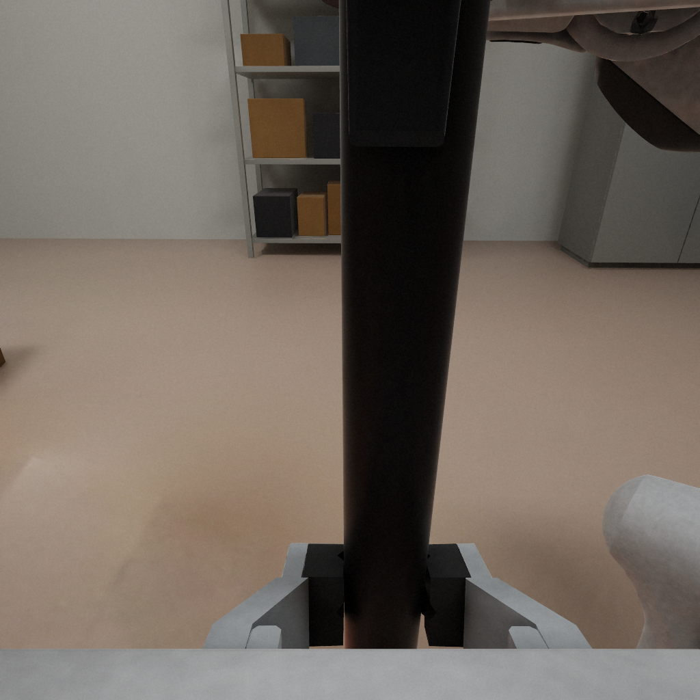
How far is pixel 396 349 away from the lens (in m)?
0.073

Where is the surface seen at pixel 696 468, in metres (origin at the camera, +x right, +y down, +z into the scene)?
(0.791, 0.271, 1.025)

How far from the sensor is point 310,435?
1136mm

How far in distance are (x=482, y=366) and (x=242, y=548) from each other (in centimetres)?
94.0

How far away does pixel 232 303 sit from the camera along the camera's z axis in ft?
6.443

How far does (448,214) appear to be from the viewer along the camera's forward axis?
6.5 centimetres

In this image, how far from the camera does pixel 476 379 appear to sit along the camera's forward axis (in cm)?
137.9

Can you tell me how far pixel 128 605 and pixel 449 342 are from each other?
34.22 inches

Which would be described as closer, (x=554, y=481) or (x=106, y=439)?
(x=554, y=481)

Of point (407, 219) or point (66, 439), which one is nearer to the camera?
point (407, 219)

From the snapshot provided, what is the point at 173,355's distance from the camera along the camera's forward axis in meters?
1.527

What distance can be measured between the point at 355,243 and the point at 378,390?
25 mm

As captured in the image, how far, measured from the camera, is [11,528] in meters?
0.877

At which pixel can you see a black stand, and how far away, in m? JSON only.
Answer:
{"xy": [433, 81], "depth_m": 0.034}

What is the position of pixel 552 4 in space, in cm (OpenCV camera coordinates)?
(8.0, -13.6, 17.7)

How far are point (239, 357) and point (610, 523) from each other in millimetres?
1246

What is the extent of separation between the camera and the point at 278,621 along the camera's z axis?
0.312 ft

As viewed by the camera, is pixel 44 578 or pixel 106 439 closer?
pixel 44 578
